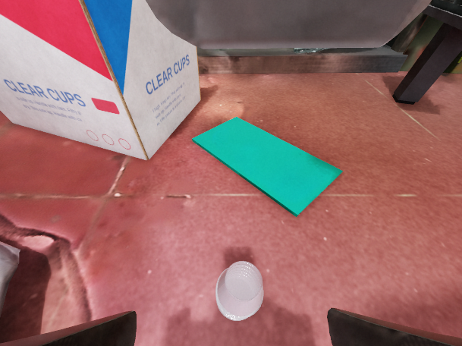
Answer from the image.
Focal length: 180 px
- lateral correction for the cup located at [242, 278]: right: 1.1 cm
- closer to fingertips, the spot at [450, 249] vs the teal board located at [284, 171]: the teal board located at [284, 171]
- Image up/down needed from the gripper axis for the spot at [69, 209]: up
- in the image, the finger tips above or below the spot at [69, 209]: below
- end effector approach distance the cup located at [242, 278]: 5.0 cm
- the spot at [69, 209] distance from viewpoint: 25.8 cm
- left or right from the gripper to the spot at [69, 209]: left
